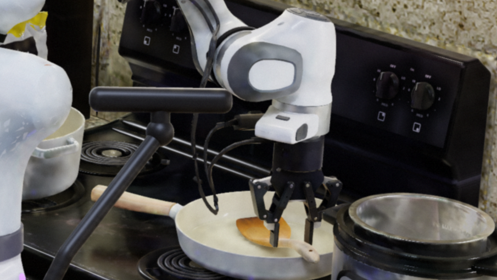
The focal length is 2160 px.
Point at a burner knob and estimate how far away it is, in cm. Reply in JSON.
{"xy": [387, 88], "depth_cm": 348.7}
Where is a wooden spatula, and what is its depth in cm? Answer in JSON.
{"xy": [313, 255], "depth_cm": 314.9}
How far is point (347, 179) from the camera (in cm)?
363.8
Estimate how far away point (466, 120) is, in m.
3.445
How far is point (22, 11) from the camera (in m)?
2.838
